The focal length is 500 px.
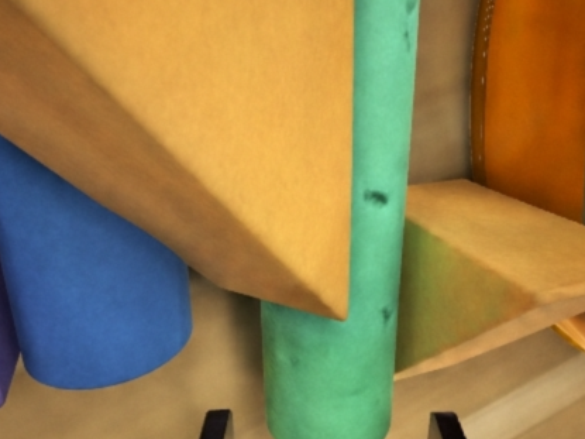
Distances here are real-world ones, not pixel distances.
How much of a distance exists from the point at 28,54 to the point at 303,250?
55mm

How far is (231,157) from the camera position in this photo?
6.8 centimetres

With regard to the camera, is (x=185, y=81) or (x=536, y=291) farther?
(x=536, y=291)

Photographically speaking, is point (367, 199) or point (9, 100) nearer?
point (9, 100)

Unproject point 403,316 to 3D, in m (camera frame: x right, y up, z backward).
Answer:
(0.031, -0.027, -0.141)

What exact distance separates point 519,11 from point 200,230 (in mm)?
107

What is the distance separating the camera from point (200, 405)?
0.162m

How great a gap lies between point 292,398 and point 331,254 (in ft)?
0.169

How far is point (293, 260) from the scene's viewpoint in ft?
0.290

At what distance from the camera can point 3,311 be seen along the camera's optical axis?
113 millimetres

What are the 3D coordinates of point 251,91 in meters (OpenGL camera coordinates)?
(-0.006, 0.018, -0.070)

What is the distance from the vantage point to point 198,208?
0.247ft

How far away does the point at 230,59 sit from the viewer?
2.56 inches

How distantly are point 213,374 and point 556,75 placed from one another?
0.131 meters

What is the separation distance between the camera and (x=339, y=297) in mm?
109

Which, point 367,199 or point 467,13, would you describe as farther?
point 467,13

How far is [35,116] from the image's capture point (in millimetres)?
65

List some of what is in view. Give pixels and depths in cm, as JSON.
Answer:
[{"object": "blue cylinder block", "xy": [105, 328], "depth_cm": 10.3}]
